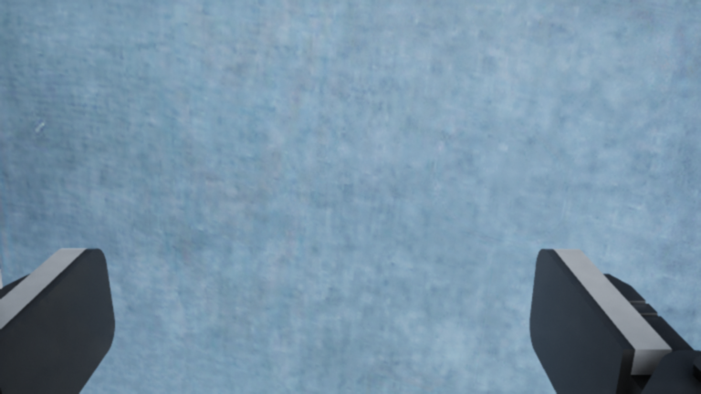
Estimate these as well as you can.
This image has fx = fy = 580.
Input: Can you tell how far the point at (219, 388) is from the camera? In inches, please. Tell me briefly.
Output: The camera is 17.8 inches from the point at (219, 388).
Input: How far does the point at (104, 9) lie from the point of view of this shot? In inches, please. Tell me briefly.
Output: Approximately 14.6 inches.
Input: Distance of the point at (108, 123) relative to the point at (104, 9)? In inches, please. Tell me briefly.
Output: It's about 2.9 inches.
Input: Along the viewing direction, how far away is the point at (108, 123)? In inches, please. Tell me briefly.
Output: 15.4 inches or so.
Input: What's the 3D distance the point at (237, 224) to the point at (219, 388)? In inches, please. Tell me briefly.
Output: Somewhere around 5.4 inches.
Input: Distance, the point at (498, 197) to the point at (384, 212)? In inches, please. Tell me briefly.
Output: 3.1 inches
